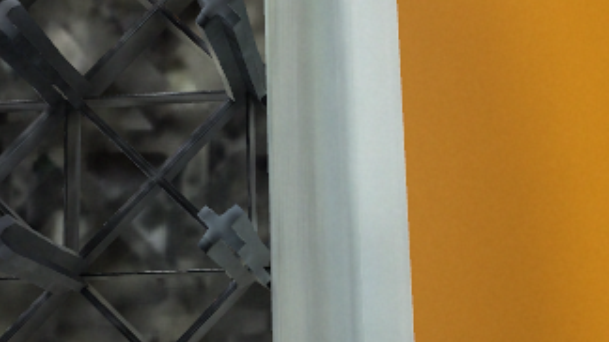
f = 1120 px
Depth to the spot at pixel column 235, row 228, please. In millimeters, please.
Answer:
~259 millimeters
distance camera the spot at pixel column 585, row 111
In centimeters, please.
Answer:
~17 centimeters
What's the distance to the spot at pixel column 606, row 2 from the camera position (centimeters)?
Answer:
~17 centimeters
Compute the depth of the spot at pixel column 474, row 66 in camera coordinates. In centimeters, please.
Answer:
~21 centimeters
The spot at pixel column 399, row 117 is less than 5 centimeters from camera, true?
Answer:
no
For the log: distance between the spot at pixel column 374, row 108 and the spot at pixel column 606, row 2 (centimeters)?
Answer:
~9 centimeters
